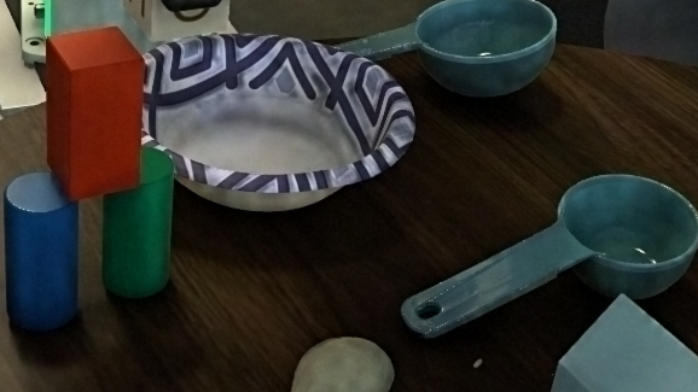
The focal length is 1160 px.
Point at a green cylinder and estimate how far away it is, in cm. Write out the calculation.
Location: (138, 228)
Edges: (102, 220), (171, 223)
Size in pixels = √((171 − 102)² + (223 − 220)²) = 69 px
True size ≈ 2.9 cm
Depth = focal length × true size ÷ size in pixels = 1160 × 2.9 ÷ 69 = 48.8 cm
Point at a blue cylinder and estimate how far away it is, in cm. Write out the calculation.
Location: (29, 263)
Edges: (41, 171), (41, 330)
Size in pixels = 330 − 171 = 159 px
True size ≈ 6.6 cm
Depth = focal length × true size ÷ size in pixels = 1160 × 6.6 ÷ 159 = 48.2 cm
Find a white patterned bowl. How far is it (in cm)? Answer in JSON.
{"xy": [245, 97], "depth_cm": 63.4}
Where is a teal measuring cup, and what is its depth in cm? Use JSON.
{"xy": [459, 40], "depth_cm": 71.3}
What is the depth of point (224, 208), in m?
0.561
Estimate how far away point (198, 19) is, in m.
0.419
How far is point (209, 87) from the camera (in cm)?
62.8
